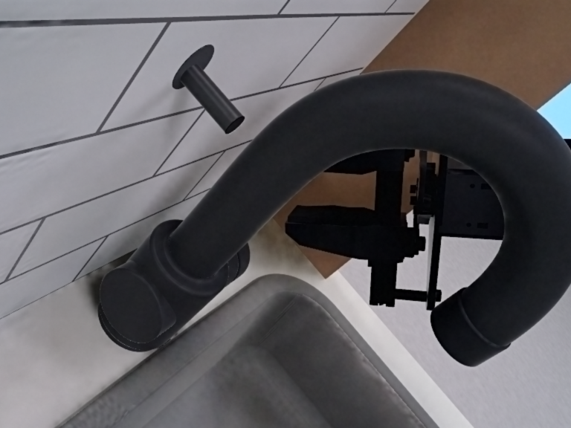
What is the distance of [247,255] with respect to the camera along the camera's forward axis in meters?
0.269

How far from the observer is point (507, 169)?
0.541 feet

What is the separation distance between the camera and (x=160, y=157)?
0.194 metres

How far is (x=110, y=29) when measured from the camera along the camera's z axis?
0.110 meters

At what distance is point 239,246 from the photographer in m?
0.209

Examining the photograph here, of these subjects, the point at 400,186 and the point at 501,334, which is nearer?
the point at 501,334

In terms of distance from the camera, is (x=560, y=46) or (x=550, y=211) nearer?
(x=550, y=211)

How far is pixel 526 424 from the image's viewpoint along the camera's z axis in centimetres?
180.3

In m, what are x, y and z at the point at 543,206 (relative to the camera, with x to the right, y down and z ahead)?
(0.074, -0.002, 0.168)

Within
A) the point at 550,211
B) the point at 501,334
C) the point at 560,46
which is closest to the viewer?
the point at 550,211

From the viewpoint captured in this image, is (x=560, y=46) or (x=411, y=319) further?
(x=411, y=319)

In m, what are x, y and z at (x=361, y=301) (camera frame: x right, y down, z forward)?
(0.050, 0.057, 0.379)

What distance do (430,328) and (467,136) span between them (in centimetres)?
171.7

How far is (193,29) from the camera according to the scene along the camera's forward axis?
0.135 meters

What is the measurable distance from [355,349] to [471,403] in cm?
149.9

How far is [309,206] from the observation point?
26.7 cm

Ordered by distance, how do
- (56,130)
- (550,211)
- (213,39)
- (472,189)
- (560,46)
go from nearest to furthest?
(56,130), (213,39), (550,211), (472,189), (560,46)

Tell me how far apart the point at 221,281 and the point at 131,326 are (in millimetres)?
40

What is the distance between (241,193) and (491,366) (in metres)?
1.890

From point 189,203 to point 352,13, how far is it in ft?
0.394

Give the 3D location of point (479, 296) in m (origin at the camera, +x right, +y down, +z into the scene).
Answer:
(0.066, 0.028, 0.200)

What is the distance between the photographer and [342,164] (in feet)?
0.777

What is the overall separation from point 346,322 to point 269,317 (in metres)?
0.046
